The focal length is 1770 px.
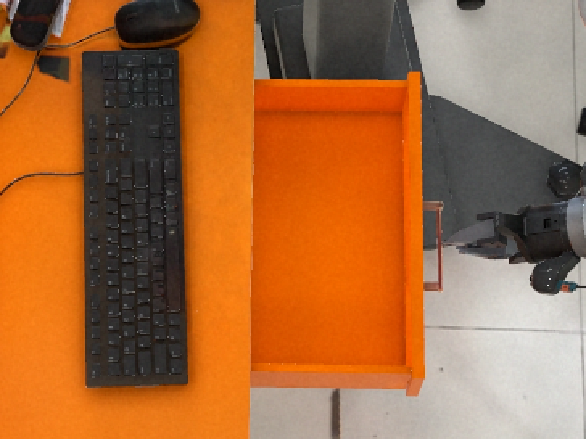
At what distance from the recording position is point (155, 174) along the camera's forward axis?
2.249 metres

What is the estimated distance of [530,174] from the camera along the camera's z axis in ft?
9.856

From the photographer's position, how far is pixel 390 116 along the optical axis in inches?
95.66

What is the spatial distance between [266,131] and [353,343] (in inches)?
12.51

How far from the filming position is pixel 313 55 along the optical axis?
2.843 metres

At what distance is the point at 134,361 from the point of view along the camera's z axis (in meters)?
2.177

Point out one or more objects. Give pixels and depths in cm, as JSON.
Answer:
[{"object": "black case", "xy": [31, 12], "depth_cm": 229.8}, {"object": "black keyboard", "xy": [123, 171], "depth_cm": 224.7}]

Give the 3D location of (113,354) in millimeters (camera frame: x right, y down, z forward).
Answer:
(-221, 167, 2177)

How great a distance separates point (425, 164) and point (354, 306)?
698 millimetres

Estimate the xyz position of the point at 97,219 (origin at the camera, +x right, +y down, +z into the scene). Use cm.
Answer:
(-24.7, 0.0, 223.0)

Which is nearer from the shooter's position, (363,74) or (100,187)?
(100,187)

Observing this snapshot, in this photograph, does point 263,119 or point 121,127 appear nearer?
point 121,127

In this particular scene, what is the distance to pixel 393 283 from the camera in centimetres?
236.2

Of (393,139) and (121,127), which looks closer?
(121,127)

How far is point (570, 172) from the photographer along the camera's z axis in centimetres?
294.2

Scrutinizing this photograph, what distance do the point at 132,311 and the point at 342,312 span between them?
1.003 ft

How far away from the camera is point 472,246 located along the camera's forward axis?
7.322 feet

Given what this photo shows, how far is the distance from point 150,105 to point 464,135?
2.903ft
